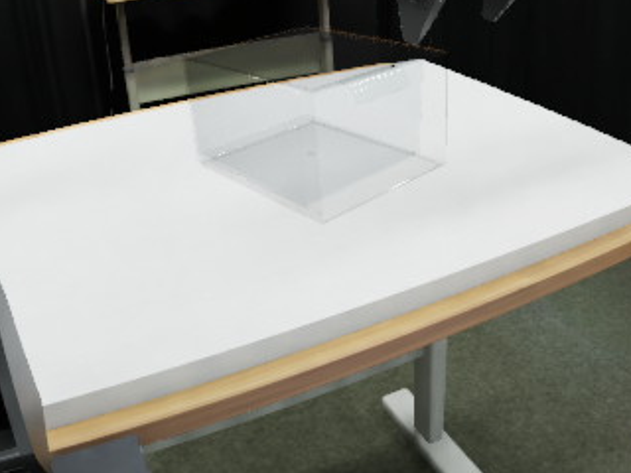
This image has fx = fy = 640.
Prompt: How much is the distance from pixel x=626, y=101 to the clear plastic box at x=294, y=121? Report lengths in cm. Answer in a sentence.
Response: The vector from pixel x=626, y=101 to the clear plastic box at x=294, y=121 has a length of 151.9 centimeters.

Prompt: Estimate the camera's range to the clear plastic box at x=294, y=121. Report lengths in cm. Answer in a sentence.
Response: The z-distance from the camera to the clear plastic box at x=294, y=121 is 47.5 centimeters.

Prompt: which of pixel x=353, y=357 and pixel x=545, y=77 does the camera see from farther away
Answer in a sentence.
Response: Comparing how far pixel x=353, y=357 and pixel x=545, y=77 are from the camera, the farther is pixel x=545, y=77.

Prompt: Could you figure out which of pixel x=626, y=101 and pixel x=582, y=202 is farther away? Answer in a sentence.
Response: Of the pair pixel x=626, y=101 and pixel x=582, y=202, the one farther out is pixel x=626, y=101.

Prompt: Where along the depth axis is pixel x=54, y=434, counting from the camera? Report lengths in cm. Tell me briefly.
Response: Pixel x=54, y=434 sits 34.9 centimeters from the camera.

